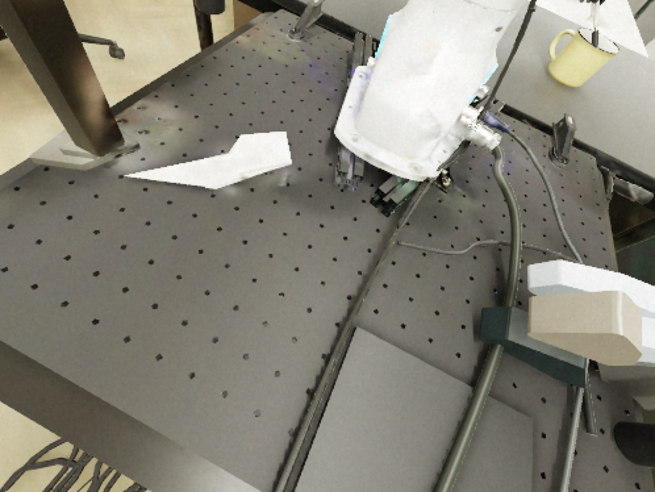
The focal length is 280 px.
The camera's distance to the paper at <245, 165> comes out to 33.1 cm.
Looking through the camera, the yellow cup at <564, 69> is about 60.6 cm away.
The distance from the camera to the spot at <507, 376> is 28.7 cm.
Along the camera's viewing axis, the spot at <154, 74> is 136.5 cm out.
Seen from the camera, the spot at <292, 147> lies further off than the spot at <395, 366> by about 10.2 cm.
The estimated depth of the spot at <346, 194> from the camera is 34.7 cm.
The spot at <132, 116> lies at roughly 33.3 cm from the camera.
